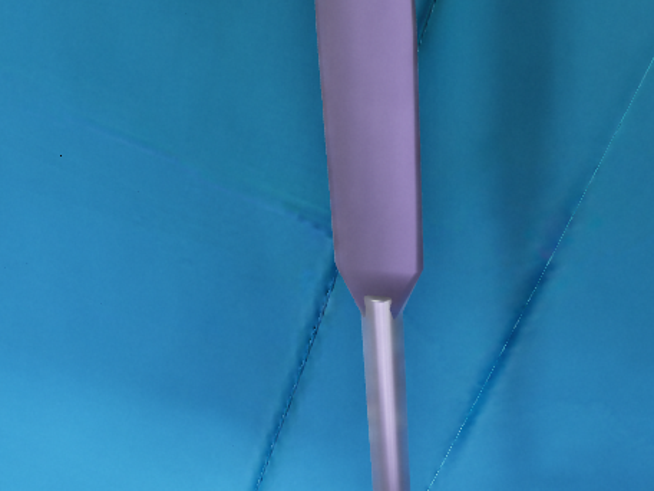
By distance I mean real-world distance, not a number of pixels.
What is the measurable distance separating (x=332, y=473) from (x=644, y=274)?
1.78 inches

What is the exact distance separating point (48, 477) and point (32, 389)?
0.046 feet

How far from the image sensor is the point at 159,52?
109 mm

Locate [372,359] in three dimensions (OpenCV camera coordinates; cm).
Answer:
(0.3, 0.9, 8.7)

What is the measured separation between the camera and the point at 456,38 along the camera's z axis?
101 millimetres

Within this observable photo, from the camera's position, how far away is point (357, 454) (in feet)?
0.427

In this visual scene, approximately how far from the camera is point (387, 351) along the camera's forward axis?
87mm

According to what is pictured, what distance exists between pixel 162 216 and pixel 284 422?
0.028m

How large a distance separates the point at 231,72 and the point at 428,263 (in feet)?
0.086

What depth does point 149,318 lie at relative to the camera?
0.414 feet

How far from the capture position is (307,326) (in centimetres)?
12.1

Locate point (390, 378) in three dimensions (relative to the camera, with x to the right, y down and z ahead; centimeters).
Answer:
(0.5, 1.0, 8.8)

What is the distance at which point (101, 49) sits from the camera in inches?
4.35

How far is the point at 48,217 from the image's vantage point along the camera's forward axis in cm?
12.3

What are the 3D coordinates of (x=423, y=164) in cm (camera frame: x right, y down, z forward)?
(0.9, -0.8, 10.9)

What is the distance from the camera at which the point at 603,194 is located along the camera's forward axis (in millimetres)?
105
